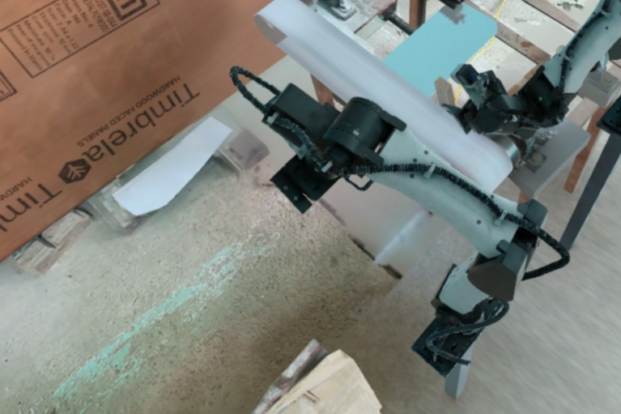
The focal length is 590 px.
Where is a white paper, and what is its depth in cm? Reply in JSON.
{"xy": [146, 192], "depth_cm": 218.4}
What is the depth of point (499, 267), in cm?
67.0
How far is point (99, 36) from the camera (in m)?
1.832
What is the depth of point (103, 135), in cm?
206.1
